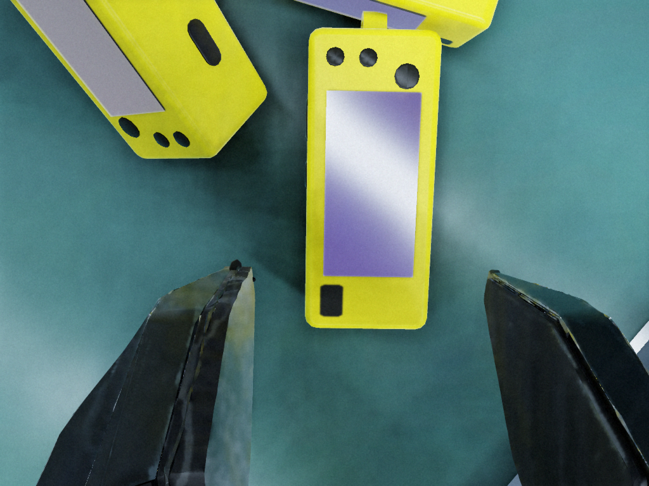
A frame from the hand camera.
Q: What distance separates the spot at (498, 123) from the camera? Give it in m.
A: 0.133 m
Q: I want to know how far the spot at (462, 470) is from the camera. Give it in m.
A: 0.149 m
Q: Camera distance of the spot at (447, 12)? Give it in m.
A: 0.104 m
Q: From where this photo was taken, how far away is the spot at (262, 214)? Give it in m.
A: 0.136 m
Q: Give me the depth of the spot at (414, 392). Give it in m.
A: 0.145 m
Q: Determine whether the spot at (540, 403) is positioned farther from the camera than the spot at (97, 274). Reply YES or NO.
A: NO
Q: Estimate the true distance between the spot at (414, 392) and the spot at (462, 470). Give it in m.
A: 0.026 m
